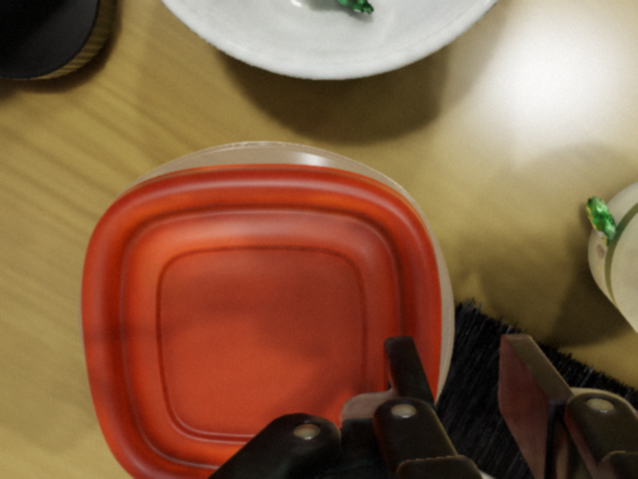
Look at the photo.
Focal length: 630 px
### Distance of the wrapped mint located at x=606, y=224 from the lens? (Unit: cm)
Looks like 24.9 centimetres.

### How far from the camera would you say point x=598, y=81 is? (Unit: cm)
Its depth is about 25.8 centimetres.

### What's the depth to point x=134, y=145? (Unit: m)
It's about 0.267 metres away.

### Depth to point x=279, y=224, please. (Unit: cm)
It's 19.1 centimetres away.

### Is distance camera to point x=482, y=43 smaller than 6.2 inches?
No.

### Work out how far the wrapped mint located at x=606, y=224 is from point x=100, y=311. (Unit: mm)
I get 190 millimetres.

